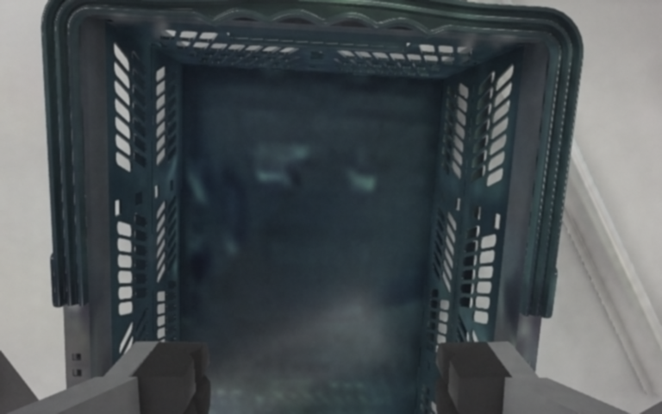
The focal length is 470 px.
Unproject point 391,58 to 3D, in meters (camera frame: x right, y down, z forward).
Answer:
(0.033, -0.081, 0.259)

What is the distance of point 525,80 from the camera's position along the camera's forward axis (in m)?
0.207

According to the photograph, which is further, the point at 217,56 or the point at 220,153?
the point at 220,153

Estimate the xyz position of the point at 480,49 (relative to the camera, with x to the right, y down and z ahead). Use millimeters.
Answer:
(71, -74, 224)

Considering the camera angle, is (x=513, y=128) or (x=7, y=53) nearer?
(x=513, y=128)

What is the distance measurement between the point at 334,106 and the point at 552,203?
0.597 feet

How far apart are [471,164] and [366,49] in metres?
0.090

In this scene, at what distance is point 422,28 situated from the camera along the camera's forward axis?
174 millimetres

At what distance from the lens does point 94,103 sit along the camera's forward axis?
0.626 ft

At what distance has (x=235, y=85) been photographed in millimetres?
329

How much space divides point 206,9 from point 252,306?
23.4 cm

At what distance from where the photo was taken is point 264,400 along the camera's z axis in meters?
0.366

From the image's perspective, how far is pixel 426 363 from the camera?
0.347m

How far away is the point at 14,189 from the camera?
0.337 m

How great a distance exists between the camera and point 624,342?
1.238 feet

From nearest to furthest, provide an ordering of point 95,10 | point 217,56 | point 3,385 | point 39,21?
point 95,10
point 217,56
point 39,21
point 3,385

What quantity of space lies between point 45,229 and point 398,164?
0.259 metres

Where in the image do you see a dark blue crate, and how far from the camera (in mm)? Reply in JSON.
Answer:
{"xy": [339, 303], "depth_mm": 357}
